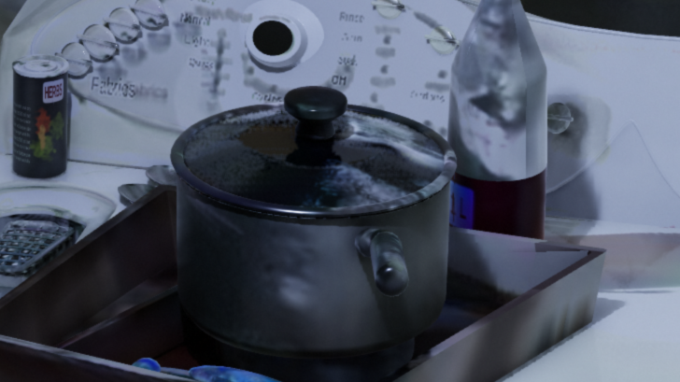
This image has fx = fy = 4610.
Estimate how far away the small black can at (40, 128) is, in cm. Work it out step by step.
Real size ≈ 9.6 cm
Edges: (40, 54), (40, 178)
Apparent size = 178 - 54 = 124 px
Distance from the camera = focal length * real size / apparent size = 4610 * 9.6 / 124 = 356.9 cm
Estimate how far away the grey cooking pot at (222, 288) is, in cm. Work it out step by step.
Real size ≈ 18.6 cm
Edges: (177, 263), (447, 271)
Apparent size = sqrt((447 - 177)^2 + (271 - 263)^2) = 270 px
Distance from the camera = focal length * real size / apparent size = 4610 * 18.6 / 270 = 317.6 cm
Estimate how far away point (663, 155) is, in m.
3.48
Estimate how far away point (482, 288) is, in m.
3.33
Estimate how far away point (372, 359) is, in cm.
318.7
